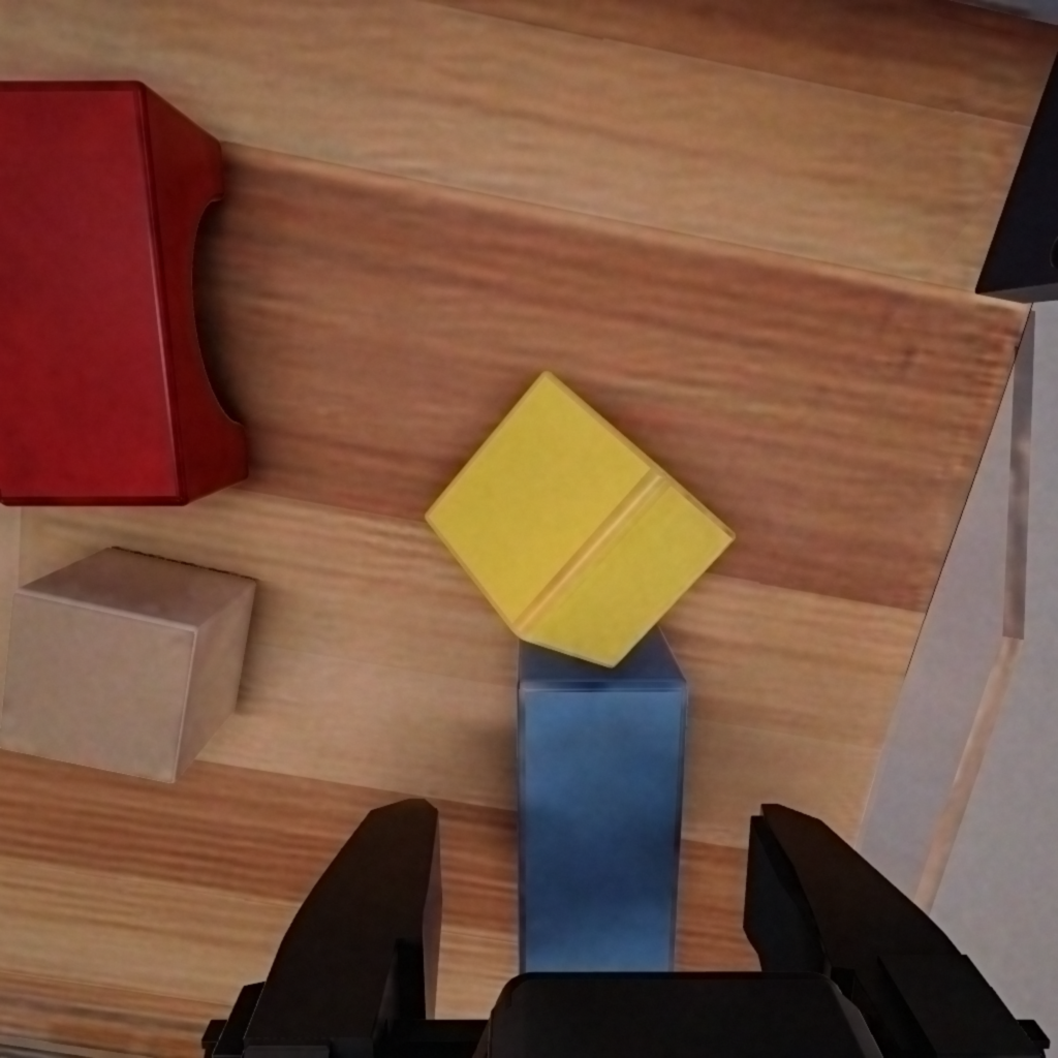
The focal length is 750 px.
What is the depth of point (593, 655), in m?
0.115
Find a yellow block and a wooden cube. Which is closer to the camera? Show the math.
Yellow block: at (578, 483), depth ≈ 10.2 cm
Wooden cube: at (82, 655), depth ≈ 12.3 cm
Depths: 10.2 < 12.3
Closer to the camera: yellow block
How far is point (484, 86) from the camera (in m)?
0.131
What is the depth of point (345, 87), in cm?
13.1
